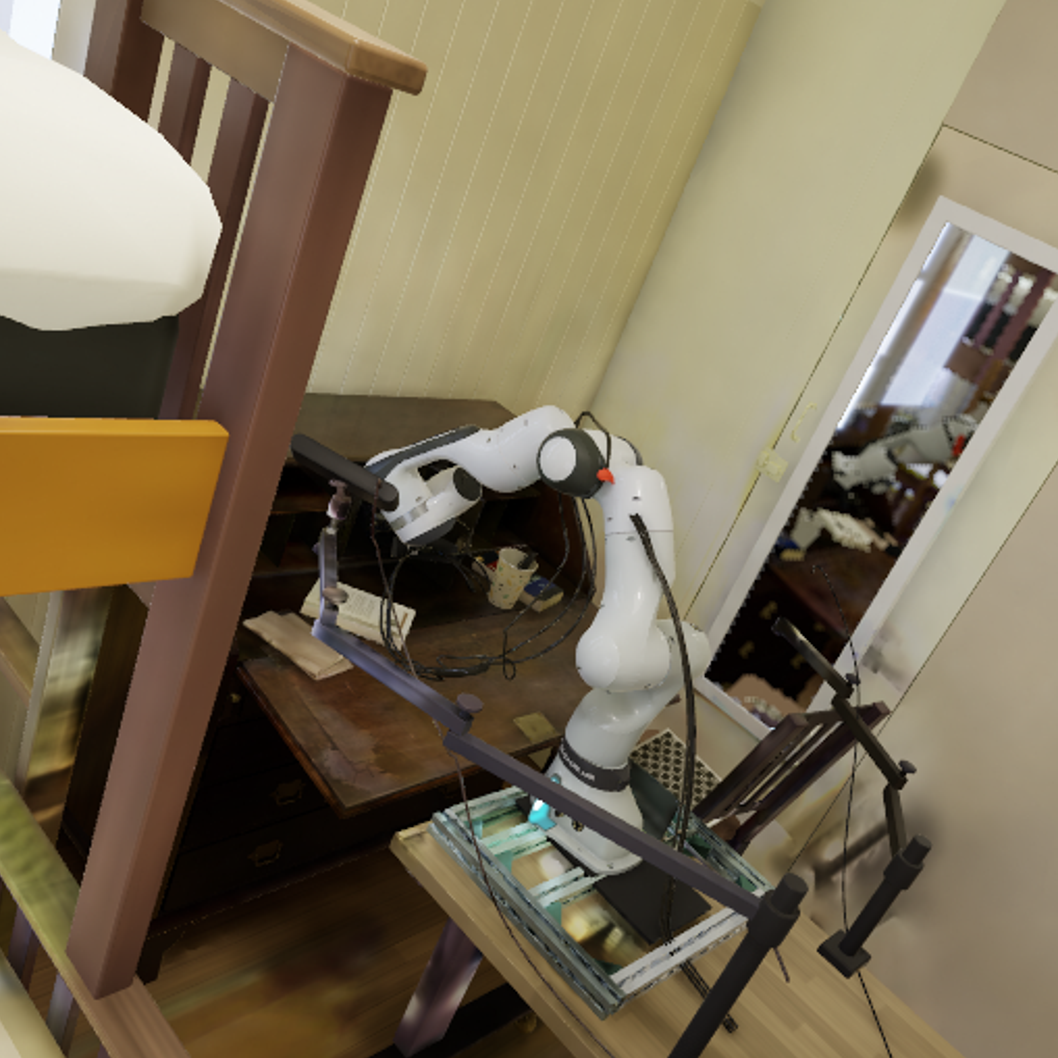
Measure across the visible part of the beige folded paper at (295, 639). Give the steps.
True size ≈ 18.6 cm
Edge pixels: (262, 614), (340, 673)
Apparent size = √((340 - 262)² + (673 - 614)²) = 98 px
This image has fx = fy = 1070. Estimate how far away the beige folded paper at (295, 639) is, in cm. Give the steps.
Distance = focal length · true size / apparent size = 1070 · 18.6 / 98 = 203.1 cm
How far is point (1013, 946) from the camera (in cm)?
246.9
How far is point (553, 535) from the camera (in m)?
2.603
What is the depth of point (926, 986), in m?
2.615
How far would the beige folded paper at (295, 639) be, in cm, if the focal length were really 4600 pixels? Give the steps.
Distance = focal length · true size / apparent size = 4600 · 18.6 / 98 = 873.1 cm
